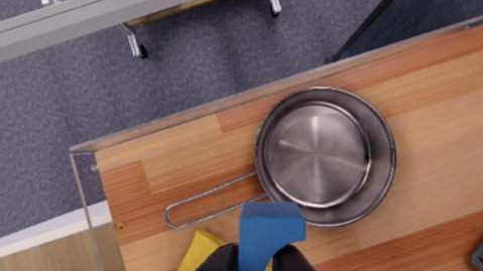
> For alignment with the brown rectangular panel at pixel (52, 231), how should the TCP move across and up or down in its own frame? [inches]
10.1 in left, then 2.1 in down.
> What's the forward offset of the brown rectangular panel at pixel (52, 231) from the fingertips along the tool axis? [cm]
Roughly 18.8 cm.
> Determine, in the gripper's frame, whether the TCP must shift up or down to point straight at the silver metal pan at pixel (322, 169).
Up.
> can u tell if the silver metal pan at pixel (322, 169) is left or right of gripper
Right.
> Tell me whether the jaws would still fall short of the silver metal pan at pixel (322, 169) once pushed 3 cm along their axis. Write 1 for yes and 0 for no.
1
